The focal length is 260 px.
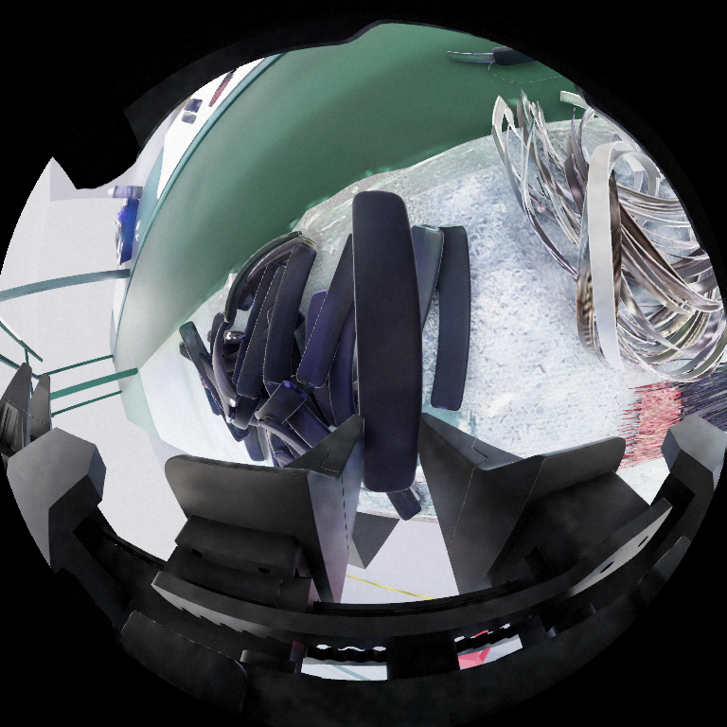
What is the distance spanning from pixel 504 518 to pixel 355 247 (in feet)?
0.33

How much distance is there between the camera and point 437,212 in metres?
0.18

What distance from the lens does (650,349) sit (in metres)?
0.10

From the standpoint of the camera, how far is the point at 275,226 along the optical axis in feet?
0.94

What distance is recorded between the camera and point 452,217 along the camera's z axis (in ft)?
0.57

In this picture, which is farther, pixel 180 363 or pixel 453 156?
pixel 180 363

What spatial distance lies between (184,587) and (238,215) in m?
0.43

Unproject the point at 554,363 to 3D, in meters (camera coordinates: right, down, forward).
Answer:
(0.146, 0.000, 0.160)

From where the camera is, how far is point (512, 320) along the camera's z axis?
0.17 metres

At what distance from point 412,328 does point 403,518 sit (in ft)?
0.71

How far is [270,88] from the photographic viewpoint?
23.8 centimetres

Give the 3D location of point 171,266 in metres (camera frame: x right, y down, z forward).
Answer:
(-0.488, -0.247, 0.497)

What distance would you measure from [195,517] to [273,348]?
19.5cm

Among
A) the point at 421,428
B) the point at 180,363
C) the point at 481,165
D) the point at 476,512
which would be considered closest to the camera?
the point at 476,512

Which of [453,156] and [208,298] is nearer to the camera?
[453,156]

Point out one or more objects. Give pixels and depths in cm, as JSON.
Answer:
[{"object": "wire sheaf", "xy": [652, 400], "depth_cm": 10.9}, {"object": "dark sleeve", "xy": [393, 449], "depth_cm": 10.0}, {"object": "dark flattened tube", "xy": [447, 386], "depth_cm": 19.1}]

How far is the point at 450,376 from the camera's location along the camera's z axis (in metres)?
0.19

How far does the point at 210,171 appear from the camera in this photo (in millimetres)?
350
